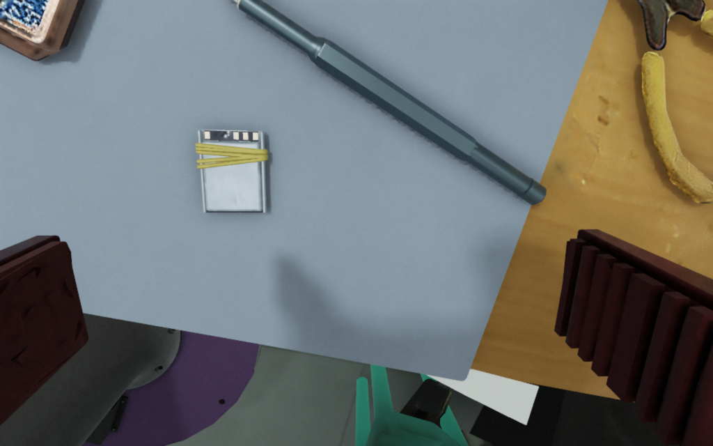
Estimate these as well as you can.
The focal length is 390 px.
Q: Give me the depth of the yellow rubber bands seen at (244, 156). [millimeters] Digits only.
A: 143
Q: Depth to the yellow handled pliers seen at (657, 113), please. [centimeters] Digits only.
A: 15.2
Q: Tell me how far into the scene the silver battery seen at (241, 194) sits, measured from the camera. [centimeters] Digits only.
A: 14.7
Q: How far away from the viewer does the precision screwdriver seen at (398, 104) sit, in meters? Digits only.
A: 0.140
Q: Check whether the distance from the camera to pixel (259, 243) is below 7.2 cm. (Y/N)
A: N
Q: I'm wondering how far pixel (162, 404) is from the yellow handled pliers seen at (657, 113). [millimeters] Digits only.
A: 909
